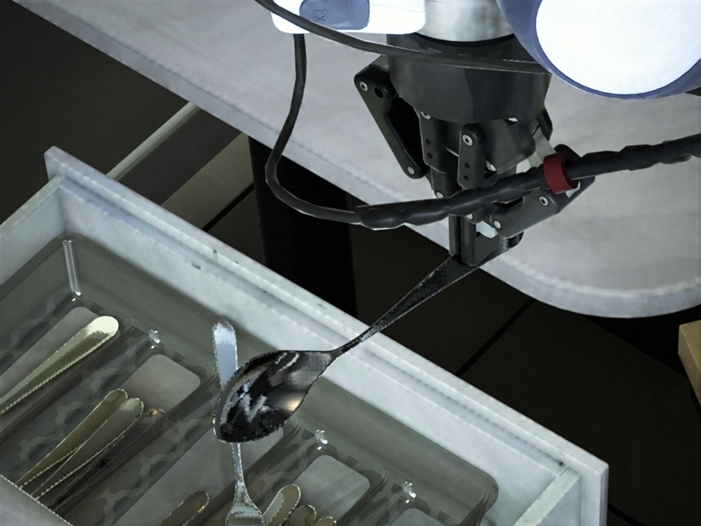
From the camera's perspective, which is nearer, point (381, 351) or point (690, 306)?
point (381, 351)

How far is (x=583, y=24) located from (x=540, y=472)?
511 mm

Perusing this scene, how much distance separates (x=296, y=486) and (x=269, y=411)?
0.306 meters

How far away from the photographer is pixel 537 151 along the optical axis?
122.6 centimetres

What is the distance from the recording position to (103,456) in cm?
157.9

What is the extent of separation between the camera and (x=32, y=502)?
128.5 centimetres

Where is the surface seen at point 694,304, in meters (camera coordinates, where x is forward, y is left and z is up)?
(1.628, -0.205, -0.025)

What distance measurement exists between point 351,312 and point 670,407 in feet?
1.481

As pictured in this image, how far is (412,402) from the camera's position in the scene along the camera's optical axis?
1524 millimetres

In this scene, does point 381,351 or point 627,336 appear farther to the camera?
point 627,336

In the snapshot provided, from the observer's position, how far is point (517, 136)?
3.997 ft

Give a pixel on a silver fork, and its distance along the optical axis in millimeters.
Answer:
[246, 513], 1537 millimeters

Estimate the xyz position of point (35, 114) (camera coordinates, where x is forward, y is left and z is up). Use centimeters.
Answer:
(243.4, 28.1, 13.2)

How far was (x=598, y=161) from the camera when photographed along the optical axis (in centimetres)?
118.2

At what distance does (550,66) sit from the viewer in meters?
1.038

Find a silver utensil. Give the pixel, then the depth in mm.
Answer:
(237, 413), 1253 mm

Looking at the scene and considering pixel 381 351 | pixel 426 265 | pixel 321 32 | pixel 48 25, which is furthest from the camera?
pixel 426 265

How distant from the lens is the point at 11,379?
1632mm

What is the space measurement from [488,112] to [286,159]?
759 millimetres
